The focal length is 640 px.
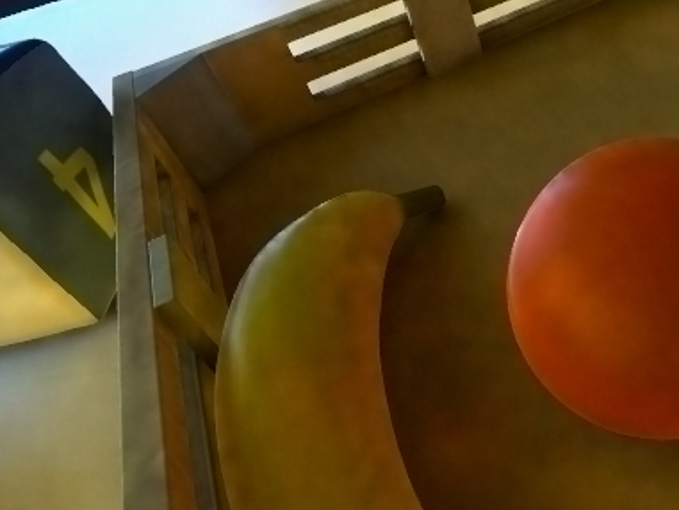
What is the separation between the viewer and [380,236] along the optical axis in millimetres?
217

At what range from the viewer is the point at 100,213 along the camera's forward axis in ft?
0.954

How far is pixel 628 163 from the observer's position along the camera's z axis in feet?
0.402

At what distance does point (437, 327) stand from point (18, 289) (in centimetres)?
15.1

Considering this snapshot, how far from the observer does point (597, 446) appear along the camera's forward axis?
0.500ft

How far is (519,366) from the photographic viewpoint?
0.589 ft

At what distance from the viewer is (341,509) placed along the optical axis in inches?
5.25

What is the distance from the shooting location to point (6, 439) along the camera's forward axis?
0.838 feet

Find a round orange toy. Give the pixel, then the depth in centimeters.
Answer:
[637,268], 11.1 centimeters

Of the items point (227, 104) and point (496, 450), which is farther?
point (227, 104)

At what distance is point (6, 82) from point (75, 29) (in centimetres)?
35.4

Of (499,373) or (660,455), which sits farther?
(499,373)

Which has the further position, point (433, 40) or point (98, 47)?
point (98, 47)

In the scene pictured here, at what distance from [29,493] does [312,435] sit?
12.4 centimetres

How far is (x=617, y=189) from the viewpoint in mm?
119

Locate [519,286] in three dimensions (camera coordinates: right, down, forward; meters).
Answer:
(0.039, 0.007, 0.135)

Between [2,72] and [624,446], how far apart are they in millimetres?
241

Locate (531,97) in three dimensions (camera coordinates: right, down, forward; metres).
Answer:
(0.087, -0.072, 0.278)
